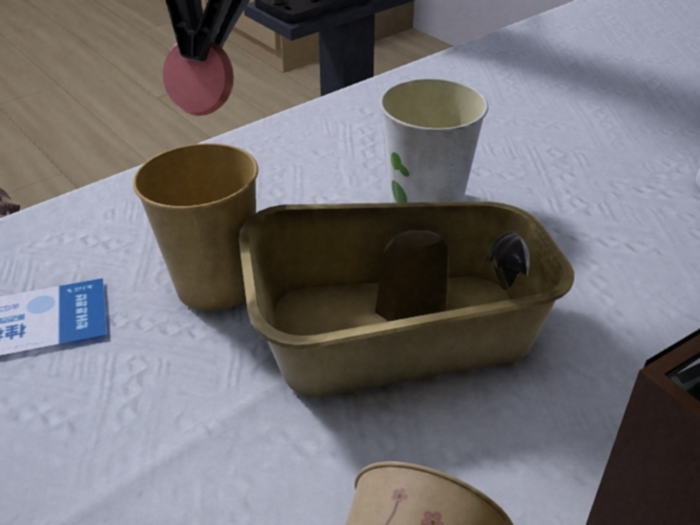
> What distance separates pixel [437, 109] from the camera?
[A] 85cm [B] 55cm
B
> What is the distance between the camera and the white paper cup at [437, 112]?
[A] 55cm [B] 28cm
A
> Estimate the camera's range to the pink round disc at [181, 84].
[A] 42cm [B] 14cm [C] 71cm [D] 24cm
A
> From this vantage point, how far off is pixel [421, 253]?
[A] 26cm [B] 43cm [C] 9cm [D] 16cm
B
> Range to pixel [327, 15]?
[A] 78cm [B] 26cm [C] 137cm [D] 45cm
A
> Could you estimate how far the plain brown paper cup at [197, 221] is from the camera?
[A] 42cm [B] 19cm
A
